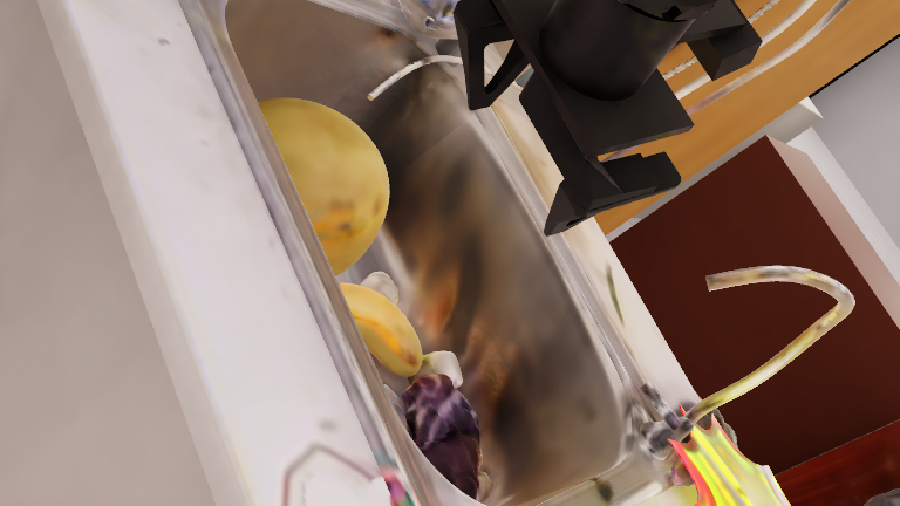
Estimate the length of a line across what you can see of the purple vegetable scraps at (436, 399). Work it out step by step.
Real size ≈ 6.1 cm
Endpoints: (429, 373), (445, 433)
Size in the image = sqrt((445 - 429)^2 + (433 - 373)^2) = 62 px
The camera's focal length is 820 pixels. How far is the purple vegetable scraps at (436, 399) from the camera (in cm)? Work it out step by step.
Depth = focal length * real size / size in the image = 820 * 6.1 / 62 = 80.7 cm
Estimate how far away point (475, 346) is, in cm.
82.1
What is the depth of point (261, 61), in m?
0.745
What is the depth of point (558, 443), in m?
0.752
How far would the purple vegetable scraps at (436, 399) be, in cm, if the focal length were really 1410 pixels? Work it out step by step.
Depth = focal length * real size / size in the image = 1410 * 6.1 / 62 = 138.7 cm
